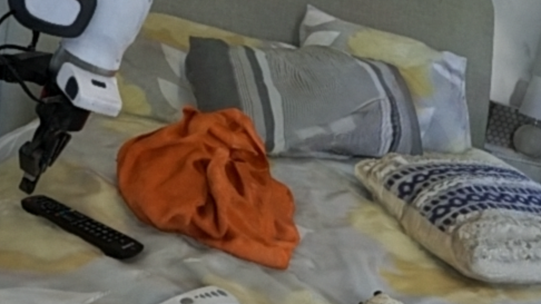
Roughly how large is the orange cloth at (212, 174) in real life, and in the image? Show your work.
Actual size ≈ 32.4 cm
Edge pixels: (123, 143), (293, 202)
Apparent size = √((293 - 123)² + (202 - 143)²) = 180 px
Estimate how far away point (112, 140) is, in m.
1.155
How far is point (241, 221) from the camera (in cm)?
77.8
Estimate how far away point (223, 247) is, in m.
0.779
